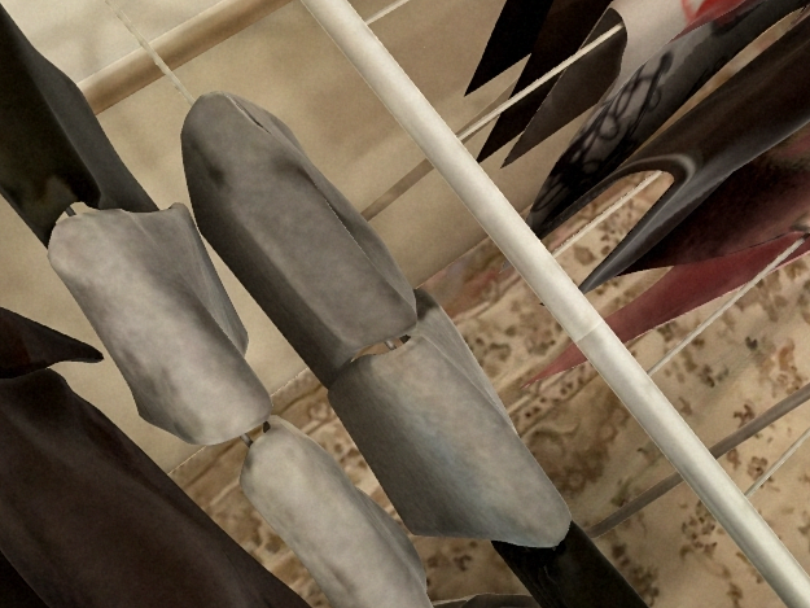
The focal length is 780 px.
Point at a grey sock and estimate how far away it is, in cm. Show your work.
Location: (346, 267)
Endpoints: (189, 110), (377, 343)
Apparent span = sqrt((377 - 189)**2 + (343 - 110)**2) = 299 px
Actual span ~ 10.7 cm
Depth = focal length * actual span / apparent span = 780 * 10.7 / 299 = 27.9 cm
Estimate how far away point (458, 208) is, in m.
1.078
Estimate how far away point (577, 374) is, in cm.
107.3
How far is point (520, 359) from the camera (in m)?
1.059
